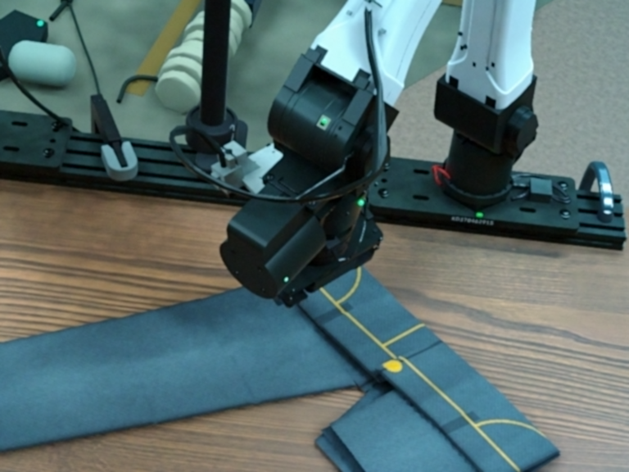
The depth gap between pixel [353, 304] and the farther pixel [598, 151] is 1.36 m.
From the lens, pixel [613, 212] is about 1.36 m away.
Pixel [217, 176] lies at roughly 1.17 m from the camera.
